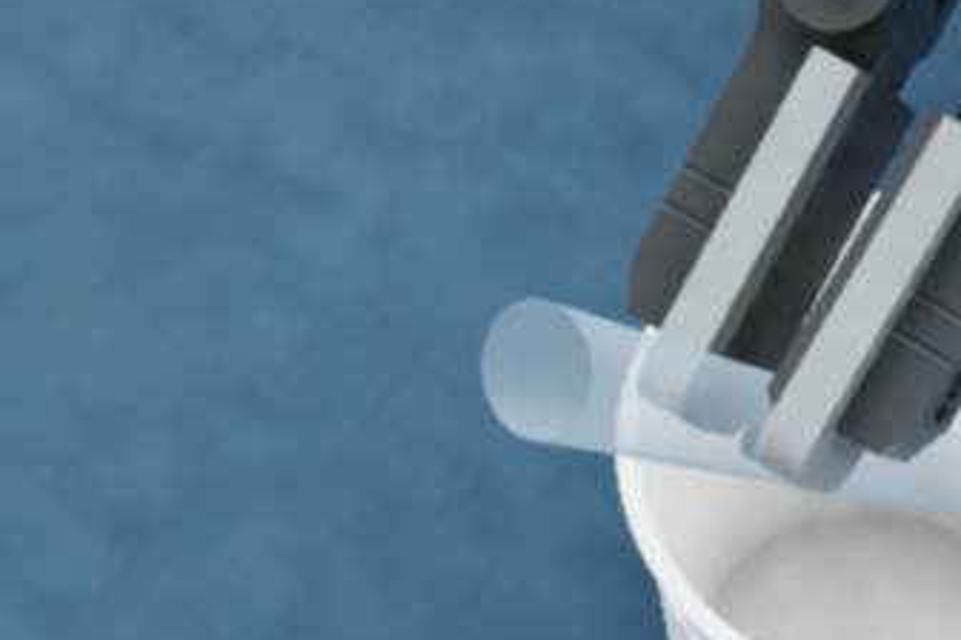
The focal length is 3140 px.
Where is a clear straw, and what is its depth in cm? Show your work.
Pixel: (562, 398)
Edges: (629, 456), (653, 334)
Size in the image = √((653 - 629)² + (456 - 334)²) = 124 px
True size ≈ 1.0 cm
Distance = focal length · true size / size in the image = 3140 · 1.0 / 124 = 25.3 cm
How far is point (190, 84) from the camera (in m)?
0.512
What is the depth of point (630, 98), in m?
0.517
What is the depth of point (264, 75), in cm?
51.4
